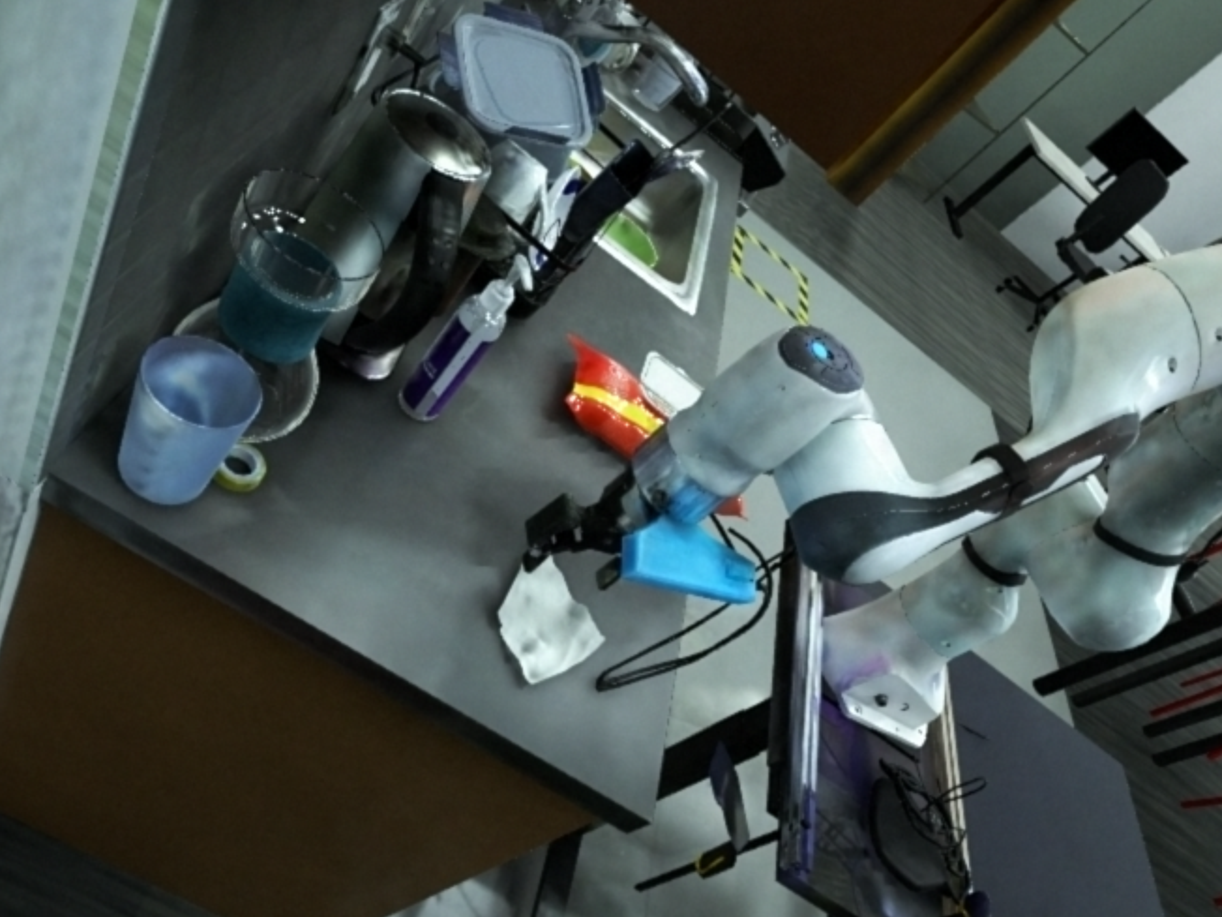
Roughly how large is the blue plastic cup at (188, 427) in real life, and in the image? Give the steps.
True size: about 13.7 cm
Opposite edges: (170, 504), (211, 339)
Size in pixels = sqrt((211 - 170)^2 + (504 - 339)^2) = 170 px
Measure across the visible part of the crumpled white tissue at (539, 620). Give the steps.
True size: about 10.1 cm
Opposite edges: (515, 579), (567, 667)
Size in pixels = sqrt((567 - 515)^2 + (667 - 579)^2) = 102 px
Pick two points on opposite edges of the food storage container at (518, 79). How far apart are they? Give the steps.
True size: about 20.7 cm
Opposite edges: (451, 27), (591, 136)
Size in pixels = sqrt((591 - 451)^2 + (136 - 27)^2) = 177 px
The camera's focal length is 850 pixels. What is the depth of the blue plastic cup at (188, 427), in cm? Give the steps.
Distance = focal length * true size / size in pixels = 850 * 13.7 / 170 = 68.5 cm
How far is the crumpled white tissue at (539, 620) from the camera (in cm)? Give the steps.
Distance = focal length * true size / size in pixels = 850 * 10.1 / 102 = 84.2 cm
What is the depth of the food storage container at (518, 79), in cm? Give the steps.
Distance = focal length * true size / size in pixels = 850 * 20.7 / 177 = 99.4 cm
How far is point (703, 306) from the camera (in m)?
1.432
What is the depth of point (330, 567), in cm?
75.4
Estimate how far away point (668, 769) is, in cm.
148.8
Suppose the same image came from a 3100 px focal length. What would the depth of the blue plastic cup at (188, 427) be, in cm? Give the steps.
Distance = focal length * true size / size in pixels = 3100 * 13.7 / 170 = 249.8 cm
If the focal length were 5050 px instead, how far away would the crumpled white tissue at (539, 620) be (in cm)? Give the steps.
Distance = focal length * true size / size in pixels = 5050 * 10.1 / 102 = 500.0 cm
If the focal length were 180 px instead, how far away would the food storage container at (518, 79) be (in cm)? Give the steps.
Distance = focal length * true size / size in pixels = 180 * 20.7 / 177 = 21.1 cm
